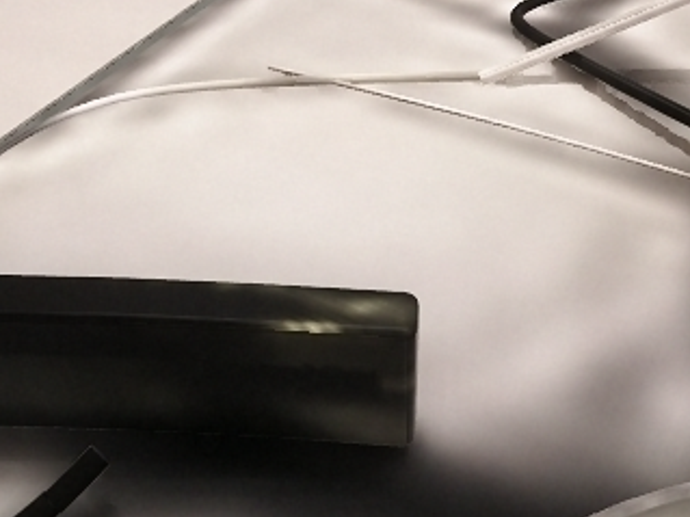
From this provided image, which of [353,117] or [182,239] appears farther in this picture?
[353,117]

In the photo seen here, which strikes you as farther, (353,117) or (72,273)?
(353,117)

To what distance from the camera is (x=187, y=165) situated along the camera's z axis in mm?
277

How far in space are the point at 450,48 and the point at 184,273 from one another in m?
0.146

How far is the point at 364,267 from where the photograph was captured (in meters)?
0.240

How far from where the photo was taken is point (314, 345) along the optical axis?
17.1 centimetres

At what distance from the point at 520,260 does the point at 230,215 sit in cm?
8.9

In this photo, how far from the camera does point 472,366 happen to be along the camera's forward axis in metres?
0.214

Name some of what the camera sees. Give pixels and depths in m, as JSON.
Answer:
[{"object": "thin black slab", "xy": [111, 340], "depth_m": 0.178}]

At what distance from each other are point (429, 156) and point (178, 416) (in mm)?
124

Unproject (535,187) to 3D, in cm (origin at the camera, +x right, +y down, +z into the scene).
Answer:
(5.9, -2.2, 26.1)

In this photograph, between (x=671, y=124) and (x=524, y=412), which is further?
(x=671, y=124)

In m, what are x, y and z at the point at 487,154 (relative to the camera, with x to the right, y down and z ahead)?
(0.047, -0.034, 0.274)

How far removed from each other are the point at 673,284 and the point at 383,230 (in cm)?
8.1

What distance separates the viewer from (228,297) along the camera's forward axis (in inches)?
6.90

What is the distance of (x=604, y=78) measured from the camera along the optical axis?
11.33 inches

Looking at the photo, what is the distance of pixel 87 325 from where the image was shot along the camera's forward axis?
6.86 inches

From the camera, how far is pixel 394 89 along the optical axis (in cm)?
30.2
